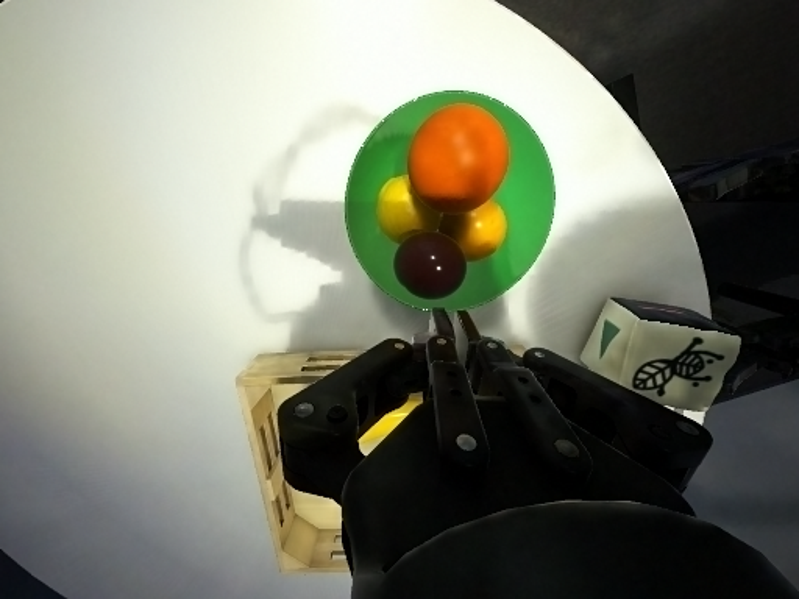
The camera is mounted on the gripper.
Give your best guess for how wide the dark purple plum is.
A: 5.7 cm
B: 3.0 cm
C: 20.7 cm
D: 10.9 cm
A
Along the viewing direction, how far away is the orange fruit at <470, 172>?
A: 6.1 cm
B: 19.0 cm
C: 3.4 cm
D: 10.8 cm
B
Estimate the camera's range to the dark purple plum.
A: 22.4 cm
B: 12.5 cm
A
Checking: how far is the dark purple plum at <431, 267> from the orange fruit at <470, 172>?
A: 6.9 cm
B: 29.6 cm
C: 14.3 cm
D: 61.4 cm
A
